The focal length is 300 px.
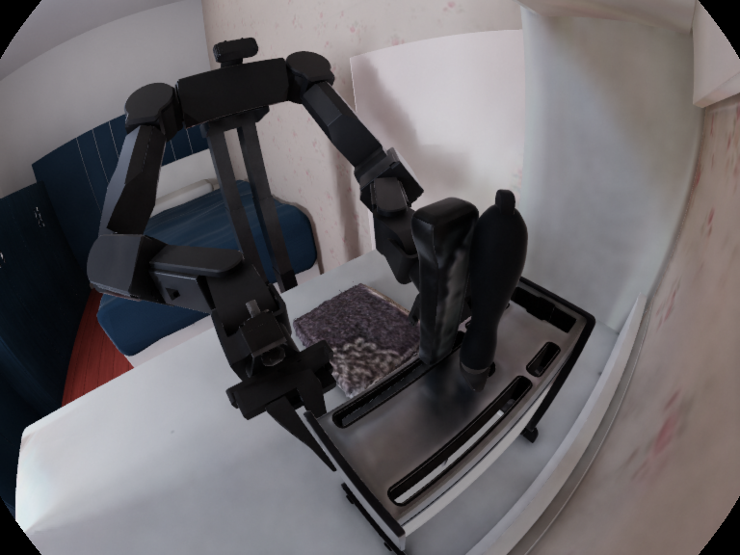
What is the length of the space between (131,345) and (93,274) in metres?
1.186

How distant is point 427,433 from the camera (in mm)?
138

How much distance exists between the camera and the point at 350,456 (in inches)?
5.17

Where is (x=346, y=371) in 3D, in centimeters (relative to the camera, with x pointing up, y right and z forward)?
(-13.3, -3.3, 40.4)

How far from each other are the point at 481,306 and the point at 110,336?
1643 millimetres

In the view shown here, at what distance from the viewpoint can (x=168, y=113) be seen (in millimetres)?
455

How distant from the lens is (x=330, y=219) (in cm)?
139.6

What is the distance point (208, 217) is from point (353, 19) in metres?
1.471

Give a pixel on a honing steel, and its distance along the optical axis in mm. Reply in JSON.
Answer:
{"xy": [493, 269], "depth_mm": 115}

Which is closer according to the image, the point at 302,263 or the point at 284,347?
the point at 284,347

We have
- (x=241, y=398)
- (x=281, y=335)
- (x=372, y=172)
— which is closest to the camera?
(x=281, y=335)

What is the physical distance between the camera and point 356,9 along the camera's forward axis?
2.099 ft

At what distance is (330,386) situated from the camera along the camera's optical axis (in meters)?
0.281

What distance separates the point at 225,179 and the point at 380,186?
19.51 inches

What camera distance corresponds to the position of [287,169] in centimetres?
158.8

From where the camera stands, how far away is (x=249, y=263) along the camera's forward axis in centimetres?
31.9

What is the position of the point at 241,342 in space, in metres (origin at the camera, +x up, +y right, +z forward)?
(-0.059, -0.116, 0.245)

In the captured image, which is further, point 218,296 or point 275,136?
point 275,136
